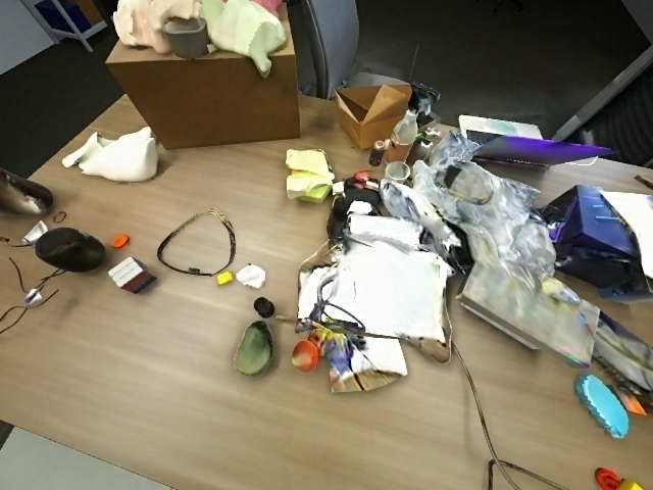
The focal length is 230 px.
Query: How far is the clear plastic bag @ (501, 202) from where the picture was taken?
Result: 591 mm.
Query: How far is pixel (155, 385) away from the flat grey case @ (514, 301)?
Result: 794 mm.
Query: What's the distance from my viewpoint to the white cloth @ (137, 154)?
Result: 725 mm.
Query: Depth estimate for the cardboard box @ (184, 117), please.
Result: 711 mm.
